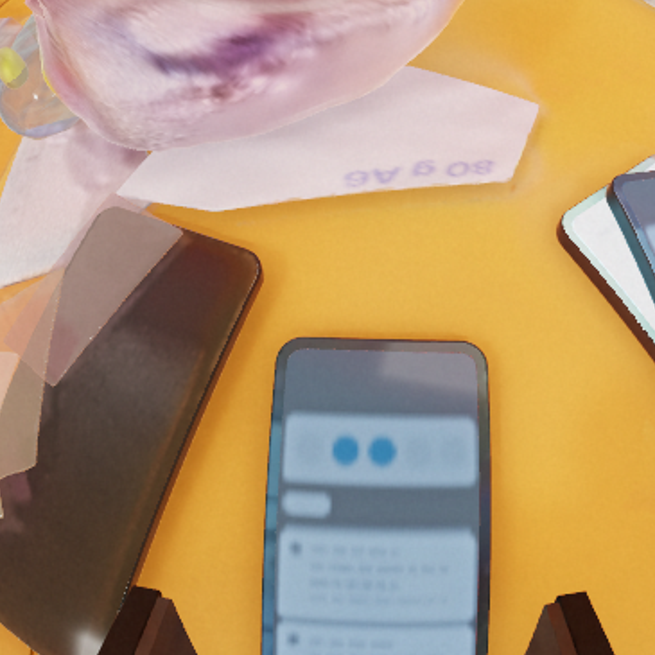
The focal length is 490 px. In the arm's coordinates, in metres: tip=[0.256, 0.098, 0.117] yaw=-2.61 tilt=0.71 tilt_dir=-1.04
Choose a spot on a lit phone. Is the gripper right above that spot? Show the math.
Lit phone: at (332, 609)
Spot straight below the gripper: (361, 609)
Error right in the image ≈ -0.009 m
Error up in the image ≈ -0.001 m
Image right, in the arm's axes = (cos(yaw), sin(yaw)) = (cos(-2.61), sin(-2.61)) = (-0.862, -0.507)
Image up, in the arm's axes = (-sin(yaw), cos(yaw)) = (0.507, -0.862)
Move = error right * image right + error up * image up = -0.009 * (-0.862, -0.507) + (-0.001) * (0.507, -0.862) = (0.007, 0.005) m
Target = tip + move = (0.256, 0.098) + (0.007, 0.005) = (0.263, 0.103) m
Length of the move = sqrt(0.007^2 + 0.005^2) = 0.009 m
Lined up (within 0.02 m)? 0.009 < 0.02, so yes
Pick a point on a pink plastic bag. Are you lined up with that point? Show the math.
Pink plastic bag: at (343, 27)
Spot straight below the gripper: (361, 609)
Error right in the image ≈ -0.007 m
Error up in the image ≈ 0.168 m
Image right, in the arm's axes = (cos(yaw), sin(yaw)) = (cos(-2.61), sin(-2.61)) = (-0.862, -0.507)
Image up, in the arm's axes = (-sin(yaw), cos(yaw)) = (0.507, -0.862)
Move = error right * image right + error up * image up = -0.007 * (-0.862, -0.507) + 0.168 * (0.507, -0.862) = (0.091, -0.141) m
Target = tip + move = (0.256, 0.098) + (0.091, -0.141) = (0.347, -0.043) m
Length of the move = sqrt(0.091^2 + (-0.141)^2) = 0.168 m
Lined up (within 0.02 m)? 0.168 >= 0.02, so no
